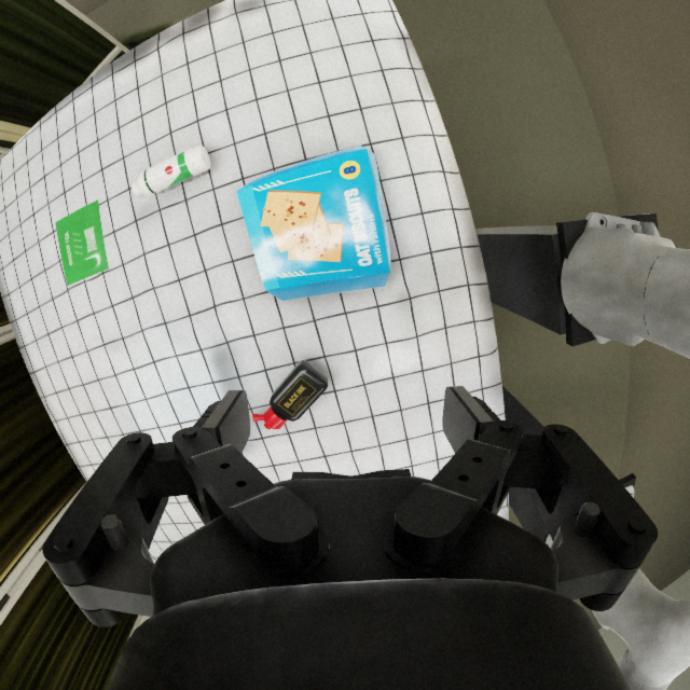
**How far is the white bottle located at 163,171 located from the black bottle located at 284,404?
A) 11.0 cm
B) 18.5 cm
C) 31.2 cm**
C) 31.2 cm

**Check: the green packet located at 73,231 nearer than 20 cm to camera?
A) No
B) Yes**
A) No

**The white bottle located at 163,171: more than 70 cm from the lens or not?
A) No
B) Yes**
A) No

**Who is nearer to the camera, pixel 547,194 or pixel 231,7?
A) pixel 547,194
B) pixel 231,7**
B) pixel 231,7

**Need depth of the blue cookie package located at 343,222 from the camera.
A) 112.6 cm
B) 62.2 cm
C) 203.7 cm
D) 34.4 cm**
D) 34.4 cm

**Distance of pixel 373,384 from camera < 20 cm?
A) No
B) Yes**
A) No

